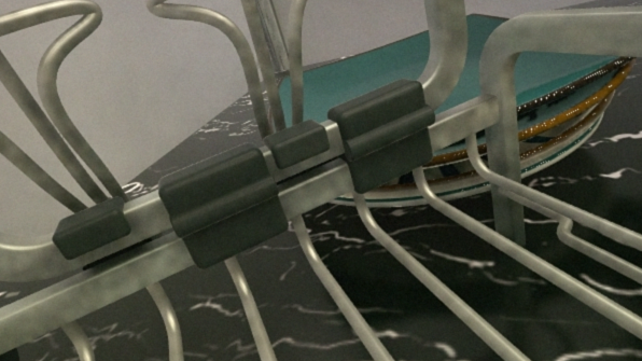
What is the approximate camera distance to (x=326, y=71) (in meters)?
0.326

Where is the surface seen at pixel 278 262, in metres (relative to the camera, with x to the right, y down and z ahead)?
(-0.023, 0.043, 0.210)

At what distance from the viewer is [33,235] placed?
0.316 metres

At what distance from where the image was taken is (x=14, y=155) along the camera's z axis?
0.094m

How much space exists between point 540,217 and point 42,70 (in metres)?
0.196

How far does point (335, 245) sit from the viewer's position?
0.209 m

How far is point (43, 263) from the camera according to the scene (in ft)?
0.336

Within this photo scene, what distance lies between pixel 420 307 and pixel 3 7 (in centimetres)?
38.0

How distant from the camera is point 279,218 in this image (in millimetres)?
121

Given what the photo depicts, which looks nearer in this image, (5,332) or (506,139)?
(5,332)

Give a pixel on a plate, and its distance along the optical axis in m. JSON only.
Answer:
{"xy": [563, 154], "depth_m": 0.180}

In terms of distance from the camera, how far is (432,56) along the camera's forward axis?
127 mm

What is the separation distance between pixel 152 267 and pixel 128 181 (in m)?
0.328

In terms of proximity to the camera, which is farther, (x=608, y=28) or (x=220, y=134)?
(x=220, y=134)

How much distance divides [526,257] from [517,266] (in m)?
0.066

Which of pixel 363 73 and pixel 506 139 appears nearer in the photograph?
pixel 506 139

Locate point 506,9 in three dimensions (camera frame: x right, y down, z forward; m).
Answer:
(0.273, -0.252, 0.577)

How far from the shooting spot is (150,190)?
355 mm

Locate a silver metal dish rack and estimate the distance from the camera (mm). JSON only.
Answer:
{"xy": [255, 186], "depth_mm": 112}
